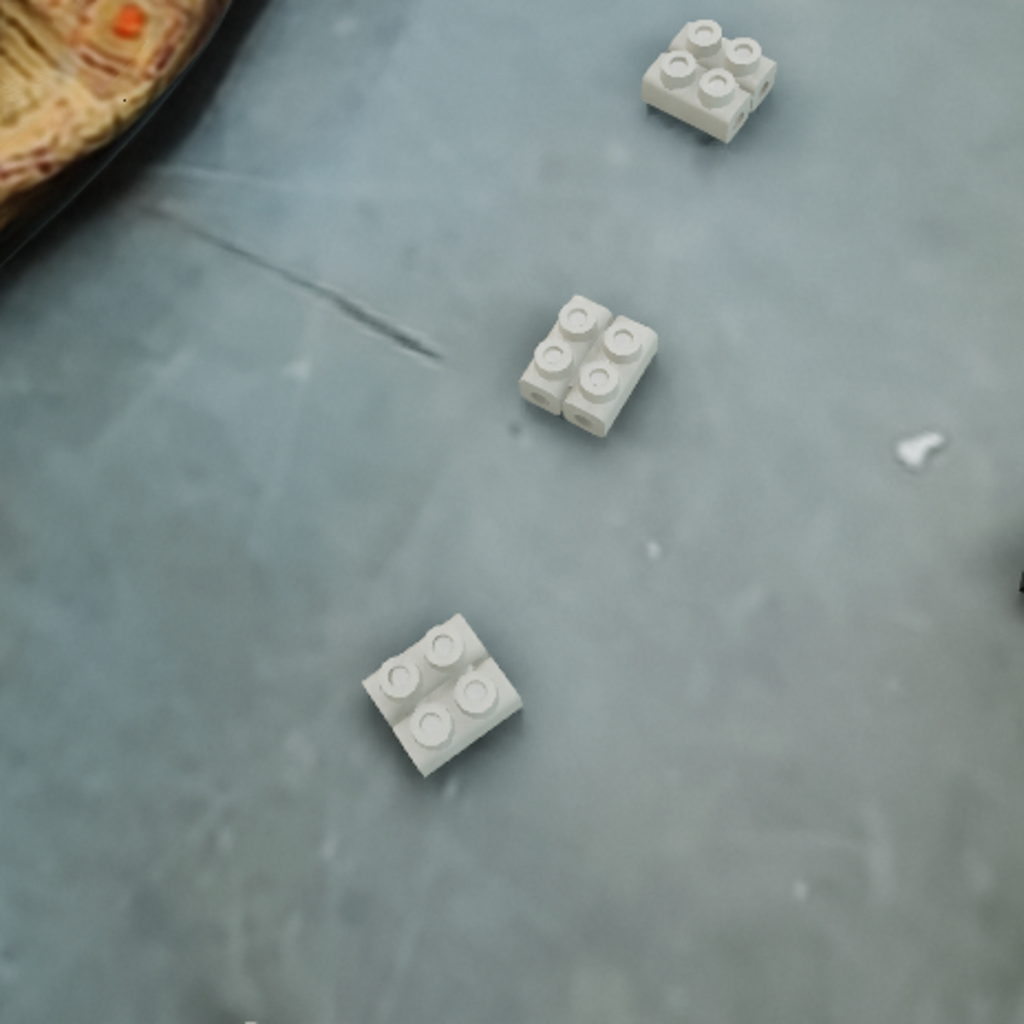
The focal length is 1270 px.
* **camera range to the white connector seen at (464, 683) (centimetres):** 24.3
* **the white connector seen at (464, 683) est. width (centimetres):** 2.4
